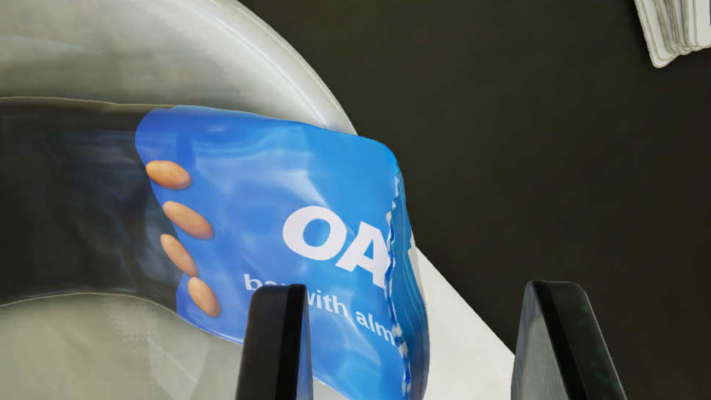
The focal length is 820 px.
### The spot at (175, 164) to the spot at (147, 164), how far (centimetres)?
0.6 cm.

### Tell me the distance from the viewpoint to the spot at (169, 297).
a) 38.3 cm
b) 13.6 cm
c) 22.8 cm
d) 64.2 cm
b) 13.6 cm

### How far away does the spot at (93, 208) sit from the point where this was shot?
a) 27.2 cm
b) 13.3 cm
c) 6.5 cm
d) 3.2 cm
b) 13.3 cm

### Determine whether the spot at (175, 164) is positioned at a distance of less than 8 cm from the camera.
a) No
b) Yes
a) No

